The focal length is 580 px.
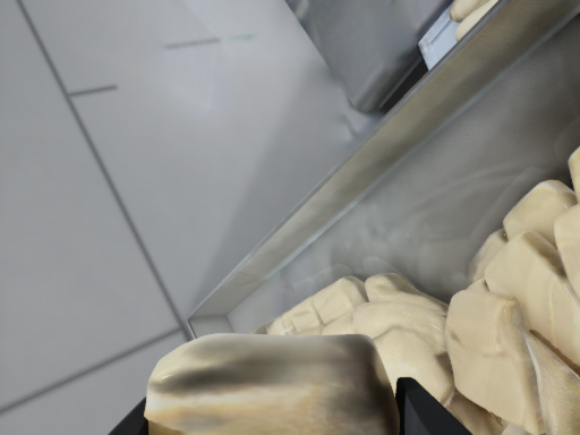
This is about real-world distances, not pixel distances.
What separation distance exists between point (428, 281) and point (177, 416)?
0.853 ft

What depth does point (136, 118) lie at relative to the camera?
66.0 centimetres

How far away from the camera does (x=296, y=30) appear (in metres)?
0.848

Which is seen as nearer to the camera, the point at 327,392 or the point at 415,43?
the point at 327,392

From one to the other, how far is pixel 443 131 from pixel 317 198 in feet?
0.296

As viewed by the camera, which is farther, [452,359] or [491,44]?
[452,359]

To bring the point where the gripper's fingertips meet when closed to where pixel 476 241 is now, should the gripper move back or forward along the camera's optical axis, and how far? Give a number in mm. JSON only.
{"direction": "forward", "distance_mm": 189}

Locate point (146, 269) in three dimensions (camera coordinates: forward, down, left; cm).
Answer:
(58.3, 5.2, 14.5)

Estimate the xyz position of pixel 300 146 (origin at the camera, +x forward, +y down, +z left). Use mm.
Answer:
(746, -92, -14)

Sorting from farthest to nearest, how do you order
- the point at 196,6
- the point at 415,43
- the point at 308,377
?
the point at 196,6, the point at 415,43, the point at 308,377

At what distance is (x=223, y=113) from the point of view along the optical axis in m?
0.717

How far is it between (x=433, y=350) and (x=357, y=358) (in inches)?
8.99

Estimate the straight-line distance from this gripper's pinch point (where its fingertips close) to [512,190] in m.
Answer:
0.202

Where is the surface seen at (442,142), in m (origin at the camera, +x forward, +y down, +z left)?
(0.299, -0.039, -0.079)

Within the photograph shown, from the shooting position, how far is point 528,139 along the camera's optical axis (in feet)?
0.856

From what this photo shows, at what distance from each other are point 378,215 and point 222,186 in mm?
343

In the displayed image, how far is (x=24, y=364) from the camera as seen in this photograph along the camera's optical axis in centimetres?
49.7

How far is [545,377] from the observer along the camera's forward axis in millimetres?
230

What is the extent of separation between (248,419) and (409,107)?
20.9cm

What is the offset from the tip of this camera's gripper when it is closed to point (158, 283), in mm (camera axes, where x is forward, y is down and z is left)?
(468, 29, 131)

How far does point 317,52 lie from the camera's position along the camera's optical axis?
2.772 feet

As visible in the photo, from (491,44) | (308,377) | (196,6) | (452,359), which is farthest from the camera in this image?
(196,6)

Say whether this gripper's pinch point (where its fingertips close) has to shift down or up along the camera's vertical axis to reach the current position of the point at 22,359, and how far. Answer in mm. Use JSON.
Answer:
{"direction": "down", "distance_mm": 85}

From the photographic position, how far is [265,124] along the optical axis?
29.08 inches

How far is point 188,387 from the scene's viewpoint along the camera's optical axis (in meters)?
0.094

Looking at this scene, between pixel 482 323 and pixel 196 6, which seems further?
pixel 196 6

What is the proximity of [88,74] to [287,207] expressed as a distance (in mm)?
275
